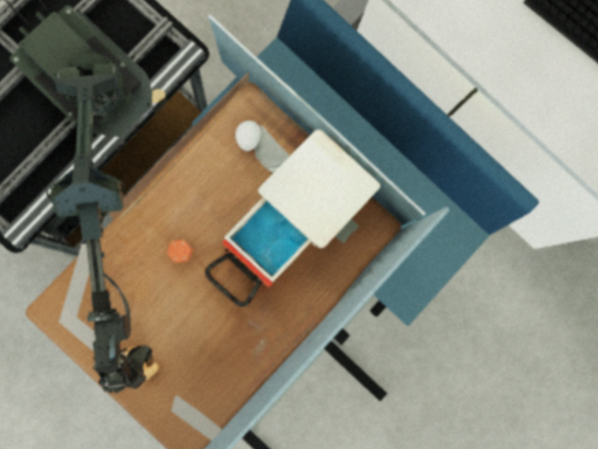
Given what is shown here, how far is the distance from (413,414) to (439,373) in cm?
13.0

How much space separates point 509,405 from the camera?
2195mm

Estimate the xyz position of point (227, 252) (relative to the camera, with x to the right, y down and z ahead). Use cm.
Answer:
(-13.2, 5.2, 151.1)

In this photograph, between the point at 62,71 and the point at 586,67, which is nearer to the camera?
the point at 62,71

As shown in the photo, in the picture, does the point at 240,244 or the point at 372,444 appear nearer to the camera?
the point at 240,244

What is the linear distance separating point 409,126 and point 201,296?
54.3 cm

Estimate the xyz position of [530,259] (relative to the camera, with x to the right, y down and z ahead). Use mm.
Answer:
(641, 97, 2237)

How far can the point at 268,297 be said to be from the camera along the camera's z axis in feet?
4.94

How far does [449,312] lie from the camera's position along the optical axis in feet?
7.25

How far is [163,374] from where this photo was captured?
148.3 centimetres

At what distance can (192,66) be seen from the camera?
5.061 ft

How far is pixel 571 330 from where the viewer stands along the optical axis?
87.57 inches

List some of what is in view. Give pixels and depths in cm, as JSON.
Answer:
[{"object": "drawer", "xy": [238, 260], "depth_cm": 145.8}, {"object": "keyboard", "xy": [578, 3], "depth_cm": 154.0}]

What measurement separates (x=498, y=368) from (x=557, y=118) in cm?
89.8

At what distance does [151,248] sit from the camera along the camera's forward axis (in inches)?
59.19

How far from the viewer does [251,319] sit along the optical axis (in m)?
1.50

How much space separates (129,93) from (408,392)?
3.765 ft

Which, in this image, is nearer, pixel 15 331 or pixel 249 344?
pixel 249 344
